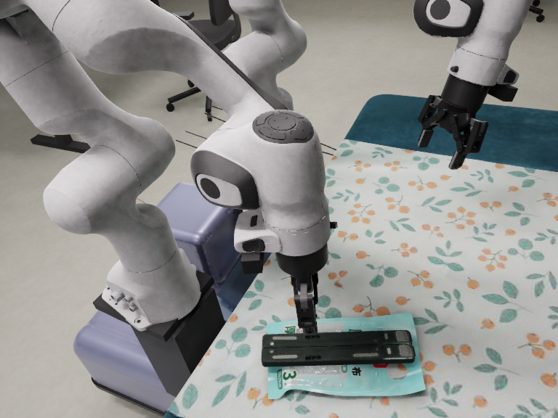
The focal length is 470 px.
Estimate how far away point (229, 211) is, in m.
1.208
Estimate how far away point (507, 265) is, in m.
0.980
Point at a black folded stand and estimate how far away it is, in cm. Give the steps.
Location: (360, 342)
Edge pixels: (261, 350), (413, 346)
Size in the image = √((413 - 261)² + (350 - 346)²) = 152 px
Physical size ≈ 27.1 cm
Distance from the camera = focal length · physical size / size in the image = 470 · 27.1 / 152 = 83.8 cm
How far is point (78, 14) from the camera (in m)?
0.522
